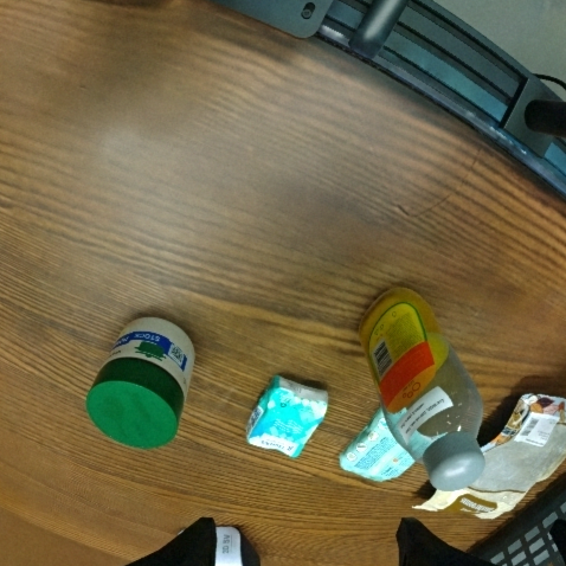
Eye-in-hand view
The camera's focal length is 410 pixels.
Teleop question: on the wrist feed, do I drive up or down to aim at the bottle near (425, 360)?

up

how far sideways is the bottle near (425, 360) from the tool tip
I need it in centimeters.

right 7.5 centimetres

In the gripper's frame, where vertically is the spot at (50, 11) compared with the gripper's line of pointing (centimeters)?

up 26.4 centimetres

If the hand keeps moving straight where it points, how far until the fingertips are level with the bottle near (425, 360) (centimeters)?

about 10.7 centimetres

Gripper needs to go left or right to reach the spot at (53, 53)?

left

How far away along the pointing direction is the spot at (50, 11) from the gripper fingertips (centimeters)?

about 11.8 centimetres

Which way must you shift to be aligned with the spot at (50, 11): left or right?

left

How far forward until the jaws are level with the spot at (53, 53) (centimeters)?

about 12.8 centimetres

